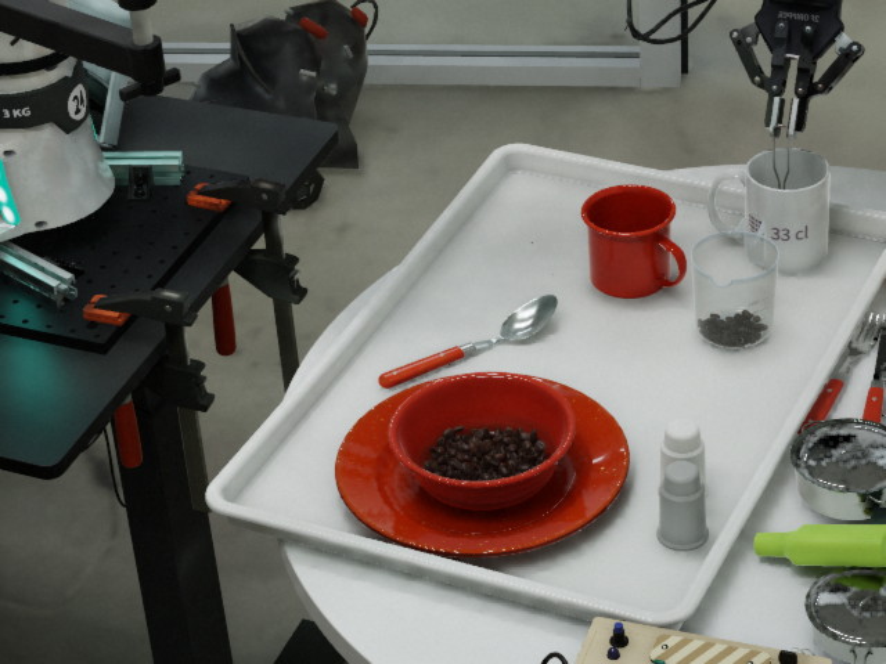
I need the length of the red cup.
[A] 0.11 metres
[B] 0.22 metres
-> A
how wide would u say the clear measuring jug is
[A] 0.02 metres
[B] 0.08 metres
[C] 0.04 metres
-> B
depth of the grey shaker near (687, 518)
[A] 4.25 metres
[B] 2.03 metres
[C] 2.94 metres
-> B
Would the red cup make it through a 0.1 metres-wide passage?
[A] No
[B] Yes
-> B
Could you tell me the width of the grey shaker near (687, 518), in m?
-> 0.04 metres
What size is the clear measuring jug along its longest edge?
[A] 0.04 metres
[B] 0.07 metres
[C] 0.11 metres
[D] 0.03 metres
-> C
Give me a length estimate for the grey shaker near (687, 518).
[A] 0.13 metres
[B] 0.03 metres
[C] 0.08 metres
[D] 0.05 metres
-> C
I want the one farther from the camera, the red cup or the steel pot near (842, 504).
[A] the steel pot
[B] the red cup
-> B
